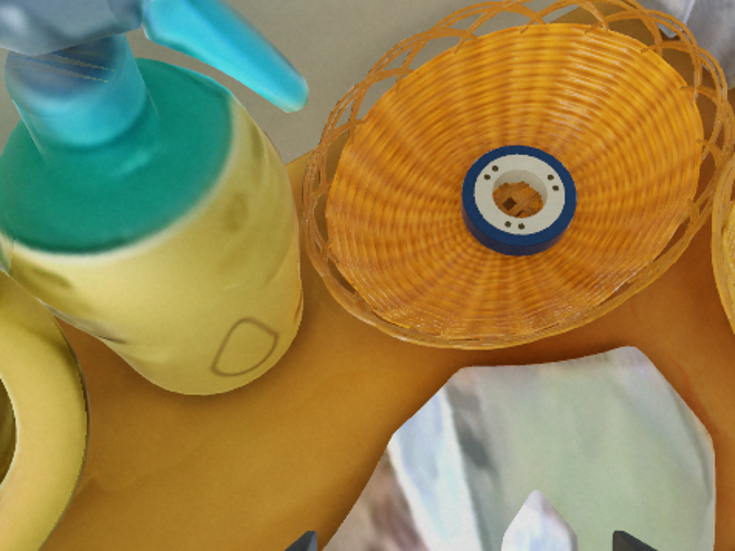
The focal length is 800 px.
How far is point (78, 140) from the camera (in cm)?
20.8
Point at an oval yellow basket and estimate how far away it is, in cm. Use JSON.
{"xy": [593, 98], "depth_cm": 38.4}
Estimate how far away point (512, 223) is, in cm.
35.6
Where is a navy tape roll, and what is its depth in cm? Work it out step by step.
Pixel: (517, 164)
Endpoints: (465, 174), (569, 226)
Size in the image = sqrt((569 - 465)**2 + (226 - 174)**2) = 116 px
True size ~ 5.3 cm
Depth = focal length * true size / size in the image = 800 * 5.3 / 116 = 36.6 cm
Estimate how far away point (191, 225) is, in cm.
23.4
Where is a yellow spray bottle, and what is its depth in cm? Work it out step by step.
Pixel: (161, 274)
Endpoints: (65, 321), (225, 86)
Size in the image = sqrt((225 - 65)**2 + (321 - 86)**2) = 284 px
True size ~ 9.0 cm
Depth = focal length * true size / size in the image = 800 * 9.0 / 284 = 25.4 cm
